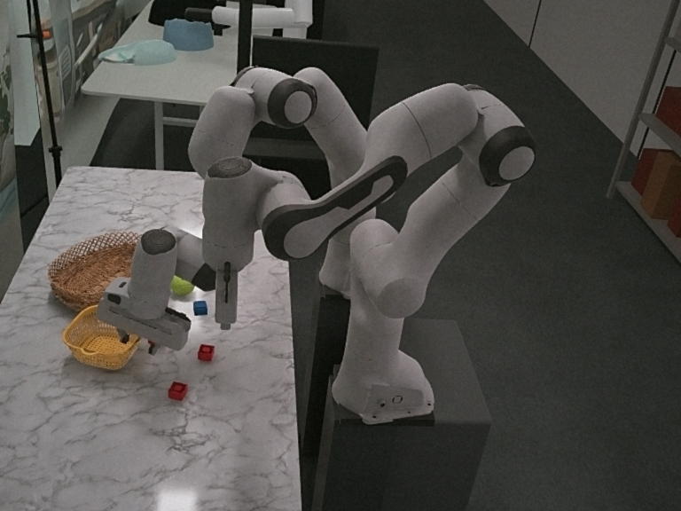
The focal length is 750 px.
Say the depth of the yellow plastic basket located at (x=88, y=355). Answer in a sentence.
The z-distance from the camera to the yellow plastic basket located at (x=88, y=355) is 1.57 m.
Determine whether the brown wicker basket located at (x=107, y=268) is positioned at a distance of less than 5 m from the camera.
Yep
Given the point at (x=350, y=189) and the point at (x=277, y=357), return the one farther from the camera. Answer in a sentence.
Depth comparison of the point at (x=350, y=189) and the point at (x=277, y=357): the farther is the point at (x=277, y=357).
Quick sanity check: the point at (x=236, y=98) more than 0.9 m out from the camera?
Yep
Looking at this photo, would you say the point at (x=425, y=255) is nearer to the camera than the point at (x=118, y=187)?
Yep
